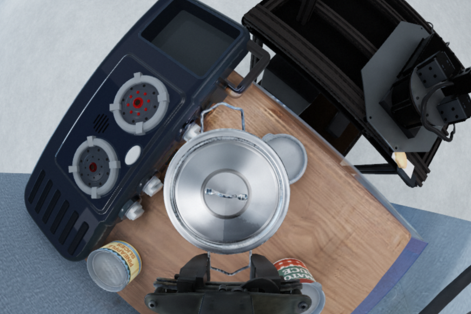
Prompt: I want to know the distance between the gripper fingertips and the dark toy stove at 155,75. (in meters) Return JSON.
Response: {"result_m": 0.251}

